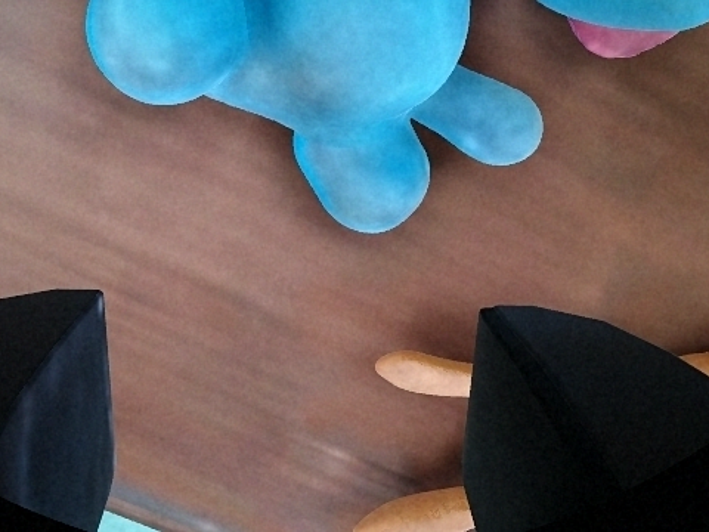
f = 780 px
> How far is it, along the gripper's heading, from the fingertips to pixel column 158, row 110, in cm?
5.3 cm in the pointing direction.
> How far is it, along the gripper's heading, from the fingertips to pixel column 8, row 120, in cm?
5.3 cm in the pointing direction.
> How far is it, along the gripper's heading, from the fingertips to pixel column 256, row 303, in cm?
5.4 cm in the pointing direction.
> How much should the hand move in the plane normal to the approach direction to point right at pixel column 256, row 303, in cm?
Move 0.7 cm to the left and 1.5 cm down.
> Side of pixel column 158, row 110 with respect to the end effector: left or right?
Left, as far as I can tell.
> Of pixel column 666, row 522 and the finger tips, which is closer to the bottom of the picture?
Pixel column 666, row 522 is closer to the bottom edge than the finger tips.
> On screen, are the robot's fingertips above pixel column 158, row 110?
No.
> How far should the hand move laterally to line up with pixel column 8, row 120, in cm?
My estimate is 4.8 cm to the left.
